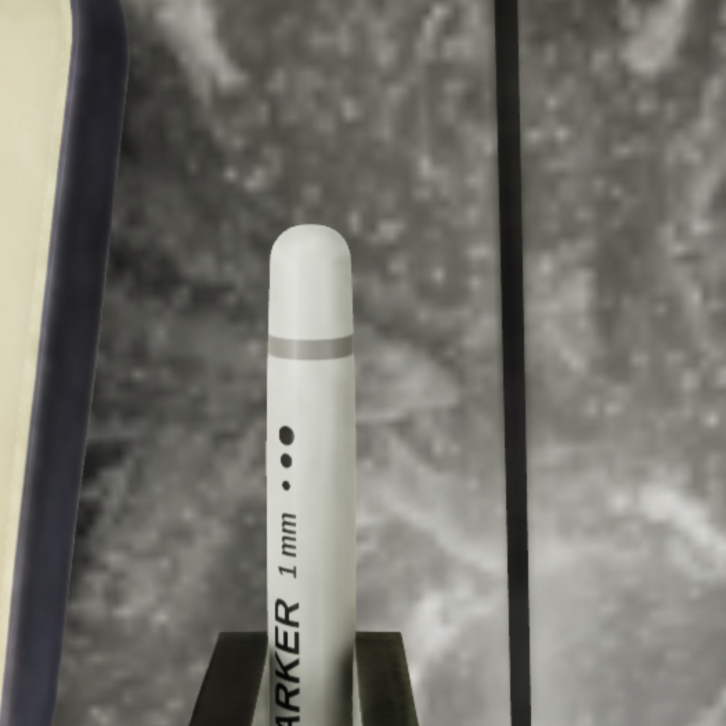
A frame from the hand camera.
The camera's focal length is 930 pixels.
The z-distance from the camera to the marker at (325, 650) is twelve centimetres.
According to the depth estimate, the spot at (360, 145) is eighteen centimetres from the camera.
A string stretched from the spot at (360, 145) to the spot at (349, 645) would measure ten centimetres.
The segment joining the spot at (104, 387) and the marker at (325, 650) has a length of nine centimetres.
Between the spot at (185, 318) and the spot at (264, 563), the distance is five centimetres.
